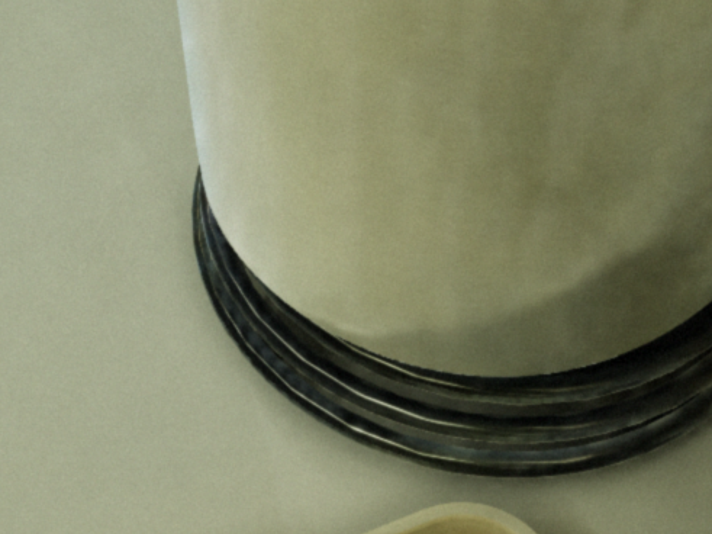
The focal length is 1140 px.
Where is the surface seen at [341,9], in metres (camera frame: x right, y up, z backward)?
(-0.002, 0.038, -0.170)

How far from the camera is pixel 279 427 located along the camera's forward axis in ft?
0.932

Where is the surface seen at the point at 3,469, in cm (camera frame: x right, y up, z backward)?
(-8.1, -4.7, -28.0)

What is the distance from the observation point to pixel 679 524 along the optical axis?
26.6 centimetres

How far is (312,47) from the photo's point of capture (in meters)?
0.181

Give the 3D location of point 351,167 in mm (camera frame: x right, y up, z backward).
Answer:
(-1, 17, -200)

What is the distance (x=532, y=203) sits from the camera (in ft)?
0.634

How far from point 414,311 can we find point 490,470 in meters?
0.062

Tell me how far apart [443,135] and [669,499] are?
13.2cm

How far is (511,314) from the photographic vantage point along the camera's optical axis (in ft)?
0.727

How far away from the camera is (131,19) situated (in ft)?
1.190

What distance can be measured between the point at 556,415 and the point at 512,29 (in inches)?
4.96

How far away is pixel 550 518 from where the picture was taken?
26.8 centimetres

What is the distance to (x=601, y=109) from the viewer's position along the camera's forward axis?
17.3cm

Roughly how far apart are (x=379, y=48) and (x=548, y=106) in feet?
0.089

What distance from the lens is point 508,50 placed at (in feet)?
0.538
